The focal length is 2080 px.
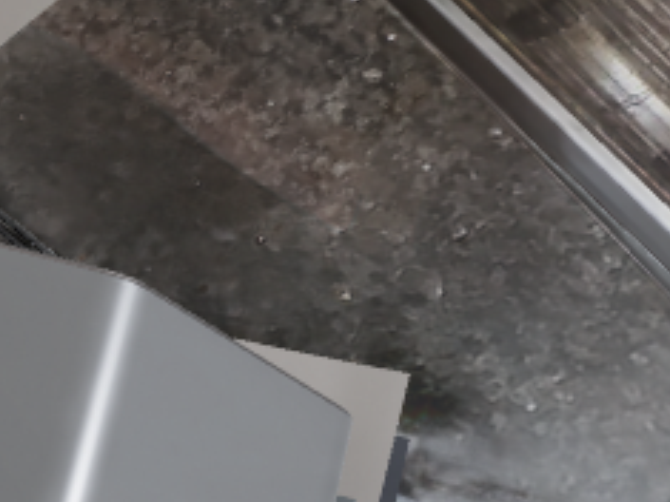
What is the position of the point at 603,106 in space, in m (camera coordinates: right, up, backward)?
(0.228, 0.124, -1.797)

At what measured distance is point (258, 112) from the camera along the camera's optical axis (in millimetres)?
1766

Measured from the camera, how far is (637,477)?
175.2cm

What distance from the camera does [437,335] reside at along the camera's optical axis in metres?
1.75

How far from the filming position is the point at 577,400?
1.76 metres

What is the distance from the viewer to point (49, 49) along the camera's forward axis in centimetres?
174.1

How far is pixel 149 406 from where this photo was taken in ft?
2.97

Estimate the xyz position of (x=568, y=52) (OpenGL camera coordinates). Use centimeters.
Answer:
(20.0, 17.1, -180.2)

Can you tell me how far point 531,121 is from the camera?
1.79 meters

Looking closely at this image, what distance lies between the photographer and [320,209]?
1.75m

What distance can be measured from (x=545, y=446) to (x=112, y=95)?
1.524ft
